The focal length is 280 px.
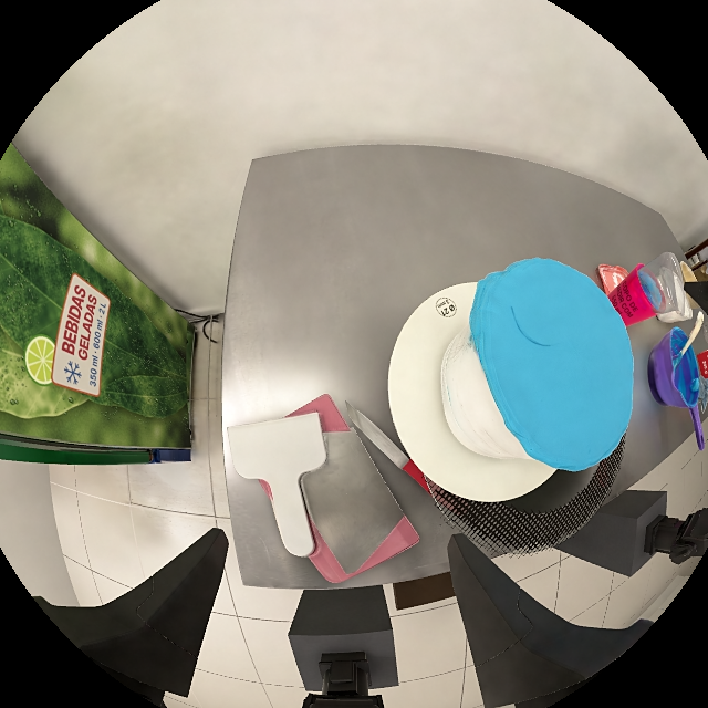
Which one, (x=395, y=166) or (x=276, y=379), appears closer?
(x=276, y=379)

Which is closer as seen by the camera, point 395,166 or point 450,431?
point 450,431

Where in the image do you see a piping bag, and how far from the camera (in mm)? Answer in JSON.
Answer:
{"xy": [656, 288], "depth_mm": 218}

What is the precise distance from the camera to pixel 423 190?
44.0cm

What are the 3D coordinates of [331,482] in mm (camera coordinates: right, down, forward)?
(-26, 147, 292)

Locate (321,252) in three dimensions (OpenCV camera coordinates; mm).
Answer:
(-48, -150, 391)

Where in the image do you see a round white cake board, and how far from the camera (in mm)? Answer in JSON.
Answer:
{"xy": [426, 438], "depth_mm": 214}

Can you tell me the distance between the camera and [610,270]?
15.57 inches

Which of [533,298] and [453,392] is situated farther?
[453,392]

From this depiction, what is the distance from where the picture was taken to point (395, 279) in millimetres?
377

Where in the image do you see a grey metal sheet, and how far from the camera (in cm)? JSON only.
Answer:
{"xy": [358, 530], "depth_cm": 27.5}

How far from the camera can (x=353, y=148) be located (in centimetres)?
48.3

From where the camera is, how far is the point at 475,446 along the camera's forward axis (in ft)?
0.655

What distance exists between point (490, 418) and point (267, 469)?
25.0 centimetres

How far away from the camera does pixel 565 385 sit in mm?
129

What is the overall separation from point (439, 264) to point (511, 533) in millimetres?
358

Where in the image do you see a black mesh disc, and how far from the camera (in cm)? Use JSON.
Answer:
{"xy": [573, 485], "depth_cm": 20.0}

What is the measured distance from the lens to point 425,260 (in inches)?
15.30

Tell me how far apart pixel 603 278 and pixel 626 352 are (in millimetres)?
433

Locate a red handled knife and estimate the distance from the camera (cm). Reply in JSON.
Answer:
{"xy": [394, 454], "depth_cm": 30.3}

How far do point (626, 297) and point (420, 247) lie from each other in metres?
0.357

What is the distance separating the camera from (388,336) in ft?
1.152

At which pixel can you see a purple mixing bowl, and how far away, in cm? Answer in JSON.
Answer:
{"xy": [659, 376], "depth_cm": 29.0}
